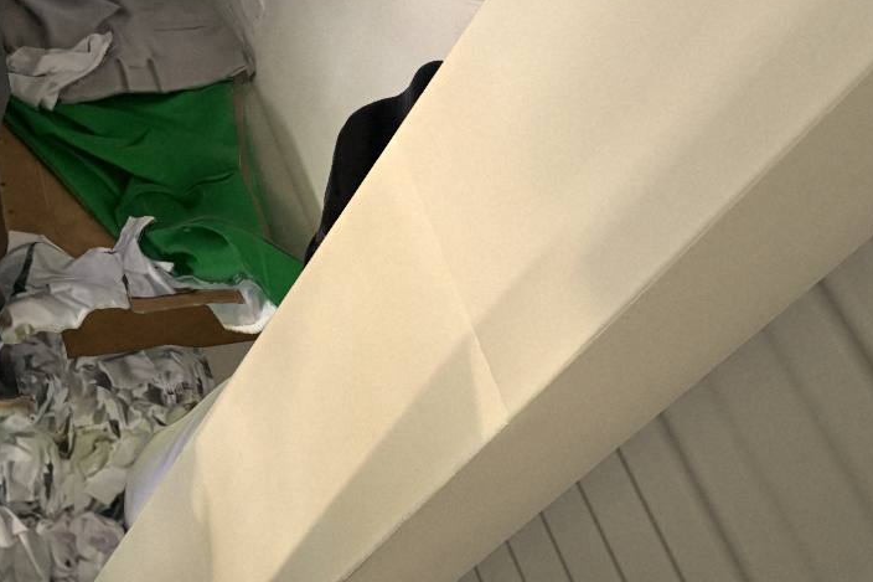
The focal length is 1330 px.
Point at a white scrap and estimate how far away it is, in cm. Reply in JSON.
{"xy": [47, 293], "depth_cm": 208.7}
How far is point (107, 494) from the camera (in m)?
2.298
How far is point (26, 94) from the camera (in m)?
2.305
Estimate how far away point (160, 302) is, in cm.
218.2
